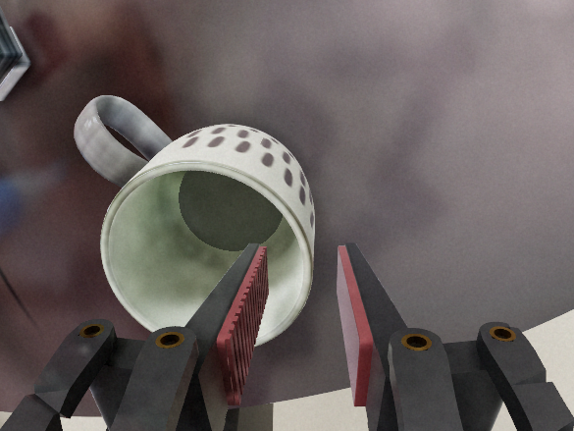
Operator: Which is more close to camera, pixel column 106, row 152 or pixel column 470, row 361?
Robot: pixel column 470, row 361
Operator: Which is more close to camera, pixel column 120, row 170 or pixel column 190, row 303?
Robot: pixel column 120, row 170
Operator: Which is more close to camera, pixel column 212, row 273 or pixel column 162, row 286?
Robot: pixel column 162, row 286
Operator: What's the depth of pixel column 264, row 153 in this frame, in millimetres?
Robot: 151
Operator: How far would I have to move to get from pixel column 120, row 170 to pixel column 212, row 273 in a straight line, in millimetres?
Robot: 105
Operator: From pixel column 106, row 152, how far is pixel column 470, row 361, in millimetres?
Robot: 148
Operator: Report the point-to-point distance between pixel column 162, row 286 and pixel column 190, row 303. I need it in millimetres.
Robot: 19
